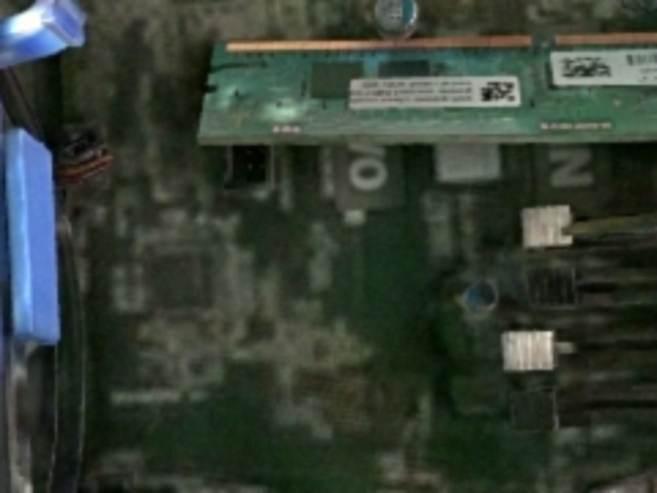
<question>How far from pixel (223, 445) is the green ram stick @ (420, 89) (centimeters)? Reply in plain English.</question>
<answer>7.4 centimetres</answer>
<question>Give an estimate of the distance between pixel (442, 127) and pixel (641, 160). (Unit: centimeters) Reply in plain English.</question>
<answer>I'd say 4.2 centimetres.</answer>
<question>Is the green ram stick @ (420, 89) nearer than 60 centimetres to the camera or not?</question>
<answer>Yes</answer>
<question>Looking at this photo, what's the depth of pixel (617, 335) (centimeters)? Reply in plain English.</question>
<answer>27.8 centimetres.</answer>
